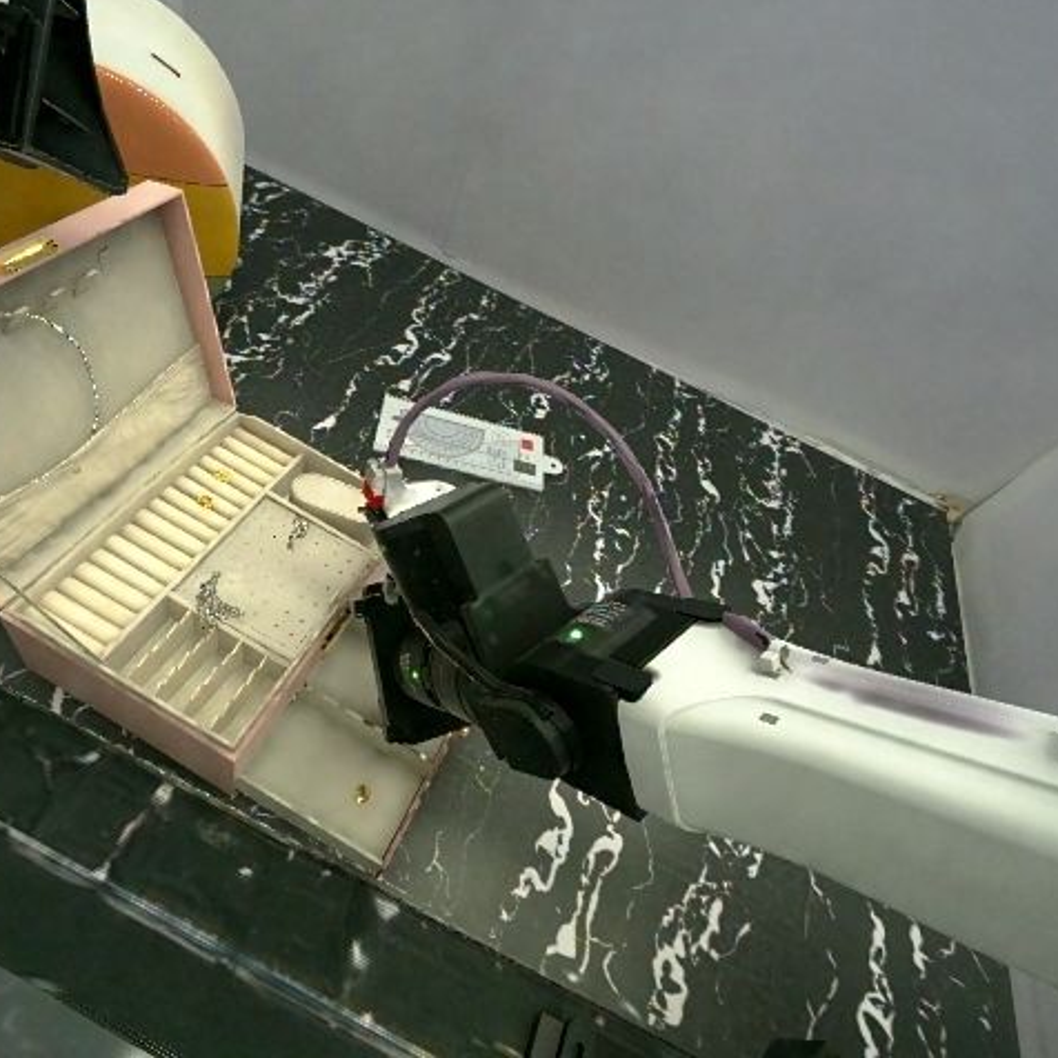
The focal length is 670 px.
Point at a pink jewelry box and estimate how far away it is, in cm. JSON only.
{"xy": [3, 381], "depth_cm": 38.1}
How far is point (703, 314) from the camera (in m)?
0.863
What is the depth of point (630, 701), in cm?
22.5
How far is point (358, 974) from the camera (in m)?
0.414
